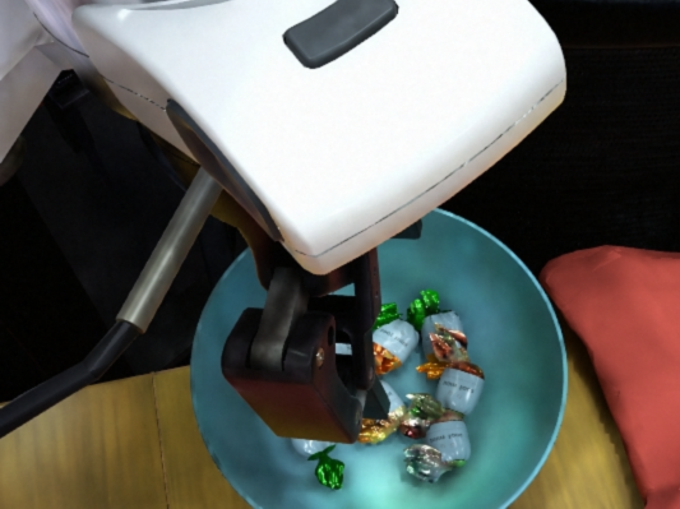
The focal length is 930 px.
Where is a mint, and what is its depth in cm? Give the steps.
Location: (456, 396)
Opposite edges: (434, 419), (464, 337)
Apparent size = √((464 - 434)² + (419 - 337)²) = 87 px
True size ≈ 4.6 cm
Depth = focal length · true size / apparent size = 930 · 4.6 / 87 = 49.2 cm
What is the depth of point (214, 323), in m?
0.44
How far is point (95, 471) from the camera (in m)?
0.46
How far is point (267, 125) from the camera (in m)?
0.17
